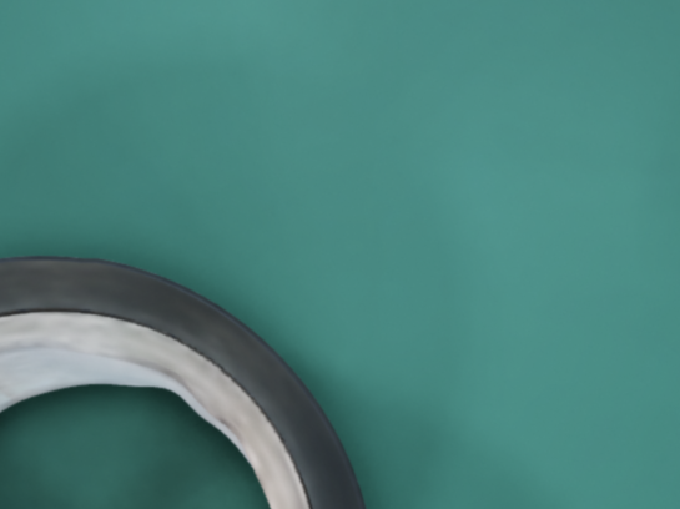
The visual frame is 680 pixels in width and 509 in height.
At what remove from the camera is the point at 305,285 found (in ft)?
0.42

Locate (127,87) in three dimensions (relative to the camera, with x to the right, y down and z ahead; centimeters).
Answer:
(-2.0, -1.6, 13.2)

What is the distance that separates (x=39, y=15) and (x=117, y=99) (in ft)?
0.04

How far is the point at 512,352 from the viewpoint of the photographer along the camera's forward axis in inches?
4.95

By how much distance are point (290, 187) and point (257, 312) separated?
0.01m

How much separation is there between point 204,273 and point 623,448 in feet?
0.14

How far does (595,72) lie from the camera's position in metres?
0.13

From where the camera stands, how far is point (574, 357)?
0.13 metres

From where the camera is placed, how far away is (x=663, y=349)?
0.413ft

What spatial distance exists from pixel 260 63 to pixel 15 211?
0.089ft

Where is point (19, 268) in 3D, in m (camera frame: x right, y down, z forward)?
(-0.025, 0.001, 0.107)

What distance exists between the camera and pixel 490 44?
132 millimetres

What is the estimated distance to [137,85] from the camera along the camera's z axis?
0.13 m

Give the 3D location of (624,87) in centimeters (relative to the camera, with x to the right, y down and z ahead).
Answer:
(2.7, -1.6, 13.1)

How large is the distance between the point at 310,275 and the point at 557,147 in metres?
0.03

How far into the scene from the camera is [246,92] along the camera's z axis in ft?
0.43

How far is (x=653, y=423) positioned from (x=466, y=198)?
0.089 feet

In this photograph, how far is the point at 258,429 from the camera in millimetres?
105
